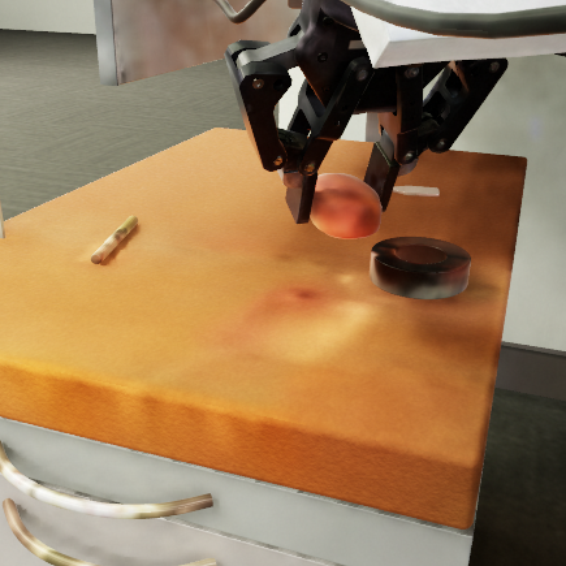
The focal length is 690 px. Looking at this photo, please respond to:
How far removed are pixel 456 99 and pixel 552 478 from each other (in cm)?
92.0

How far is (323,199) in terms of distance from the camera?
370 mm

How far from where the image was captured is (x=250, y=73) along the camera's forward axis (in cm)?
29.9

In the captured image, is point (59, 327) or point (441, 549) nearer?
point (441, 549)

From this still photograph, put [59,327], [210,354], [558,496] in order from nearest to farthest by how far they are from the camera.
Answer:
1. [210,354]
2. [59,327]
3. [558,496]

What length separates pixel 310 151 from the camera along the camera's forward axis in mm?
344

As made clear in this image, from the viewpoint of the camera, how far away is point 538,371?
130.5 centimetres

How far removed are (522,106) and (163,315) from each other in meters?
0.930

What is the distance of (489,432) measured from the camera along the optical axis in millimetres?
1215

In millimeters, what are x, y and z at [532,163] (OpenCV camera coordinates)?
(427, -204, 1182)

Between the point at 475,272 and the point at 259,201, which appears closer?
the point at 475,272

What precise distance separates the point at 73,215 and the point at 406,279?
0.293 metres

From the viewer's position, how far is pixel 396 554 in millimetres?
332

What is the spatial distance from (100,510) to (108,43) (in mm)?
298

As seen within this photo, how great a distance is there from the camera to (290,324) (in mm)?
406

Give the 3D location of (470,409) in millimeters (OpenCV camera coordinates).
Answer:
(89, 60, 330)

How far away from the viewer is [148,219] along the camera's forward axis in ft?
1.876
